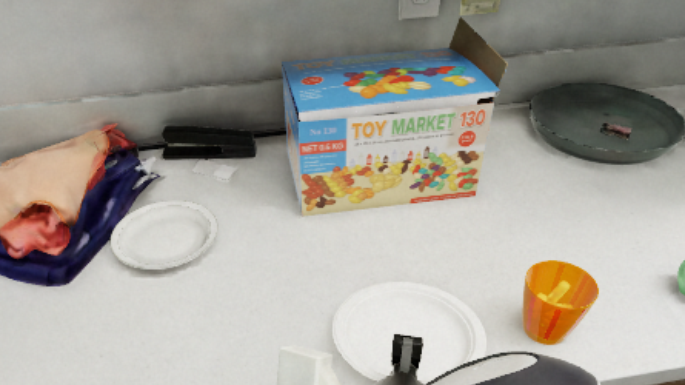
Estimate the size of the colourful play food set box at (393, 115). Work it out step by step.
Real size: about 29.8 cm
Endpoints: (286, 128), (494, 103)
Apparent size = sqrt((494 - 286)^2 + (128 - 103)^2) = 209 px
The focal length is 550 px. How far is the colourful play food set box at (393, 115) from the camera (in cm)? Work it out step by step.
Depth = focal length * real size / apparent size = 550 * 29.8 / 209 = 78.4 cm
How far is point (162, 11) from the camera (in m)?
0.88
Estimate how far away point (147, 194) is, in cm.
90.8
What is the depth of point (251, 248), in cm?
80.0
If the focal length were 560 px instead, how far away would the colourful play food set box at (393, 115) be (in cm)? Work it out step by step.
Depth = focal length * real size / apparent size = 560 * 29.8 / 209 = 79.8 cm
